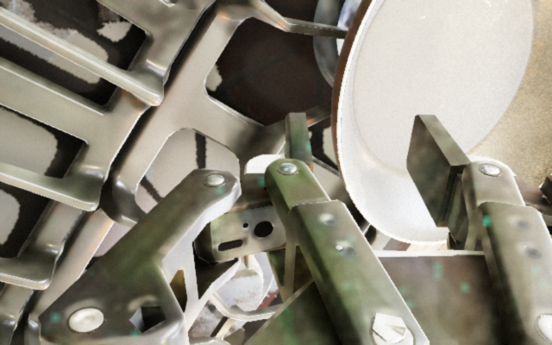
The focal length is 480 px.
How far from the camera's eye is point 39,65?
0.248 m

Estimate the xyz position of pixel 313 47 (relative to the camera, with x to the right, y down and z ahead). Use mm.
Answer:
(25, -82, 312)

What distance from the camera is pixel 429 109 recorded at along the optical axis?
0.970ft

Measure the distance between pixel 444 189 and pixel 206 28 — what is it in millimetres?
163

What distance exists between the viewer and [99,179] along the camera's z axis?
0.254 metres

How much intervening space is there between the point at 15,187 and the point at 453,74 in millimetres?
267

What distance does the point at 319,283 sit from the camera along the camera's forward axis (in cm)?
8.4

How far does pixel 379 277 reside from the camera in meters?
0.081

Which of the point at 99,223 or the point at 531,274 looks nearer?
the point at 531,274

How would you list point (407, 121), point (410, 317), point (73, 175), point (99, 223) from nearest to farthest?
point (410, 317)
point (73, 175)
point (99, 223)
point (407, 121)

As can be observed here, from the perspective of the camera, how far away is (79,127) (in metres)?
0.243

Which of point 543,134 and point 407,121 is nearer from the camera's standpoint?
point 407,121

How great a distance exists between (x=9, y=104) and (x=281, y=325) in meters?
0.200

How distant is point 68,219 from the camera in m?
0.262

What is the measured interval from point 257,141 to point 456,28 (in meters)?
0.133

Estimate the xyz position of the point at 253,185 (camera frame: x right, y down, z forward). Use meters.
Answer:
(-0.006, 0.004, 0.125)

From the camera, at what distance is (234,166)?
1.070 ft
